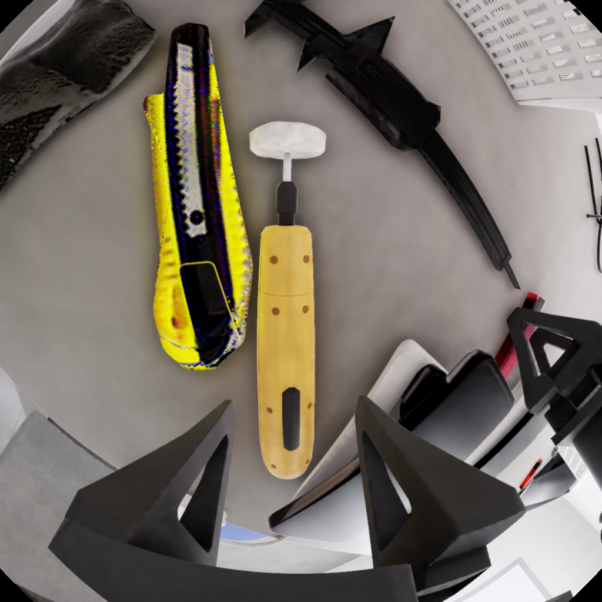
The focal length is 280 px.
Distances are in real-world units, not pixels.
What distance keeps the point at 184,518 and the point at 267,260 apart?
0.334 ft

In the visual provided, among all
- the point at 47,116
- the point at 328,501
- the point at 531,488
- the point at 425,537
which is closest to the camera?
the point at 425,537

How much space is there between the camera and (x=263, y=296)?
0.344 feet

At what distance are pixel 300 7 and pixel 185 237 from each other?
119 mm

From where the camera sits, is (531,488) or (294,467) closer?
(294,467)

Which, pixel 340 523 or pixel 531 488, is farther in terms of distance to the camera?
pixel 531 488

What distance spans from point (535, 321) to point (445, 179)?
0.119m

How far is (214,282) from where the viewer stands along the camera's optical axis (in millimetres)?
103

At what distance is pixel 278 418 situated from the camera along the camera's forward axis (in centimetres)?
11.6

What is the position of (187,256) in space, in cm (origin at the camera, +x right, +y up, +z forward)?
(-4.4, 1.8, 10.2)

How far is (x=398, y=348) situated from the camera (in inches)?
5.60

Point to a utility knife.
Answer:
(176, 116)

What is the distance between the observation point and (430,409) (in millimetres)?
116

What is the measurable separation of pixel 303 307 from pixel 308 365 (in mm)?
26

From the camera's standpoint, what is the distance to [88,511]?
0.106 ft

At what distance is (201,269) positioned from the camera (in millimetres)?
101

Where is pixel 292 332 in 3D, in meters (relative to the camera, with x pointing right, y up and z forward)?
(-0.003, -0.012, 0.105)

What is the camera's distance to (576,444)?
9.3 centimetres
